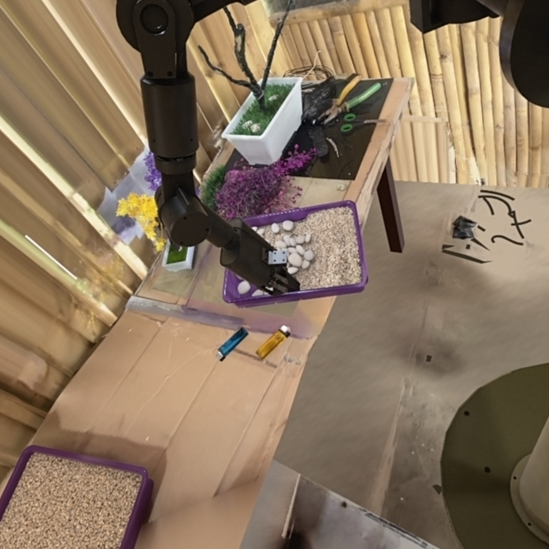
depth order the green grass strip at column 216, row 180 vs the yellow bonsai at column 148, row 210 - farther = The green grass strip.
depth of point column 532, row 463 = 0.803 metres.
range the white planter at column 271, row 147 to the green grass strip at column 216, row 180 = 0.190 metres.
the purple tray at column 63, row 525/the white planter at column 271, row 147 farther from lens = The white planter.
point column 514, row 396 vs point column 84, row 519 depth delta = 0.338 metres.
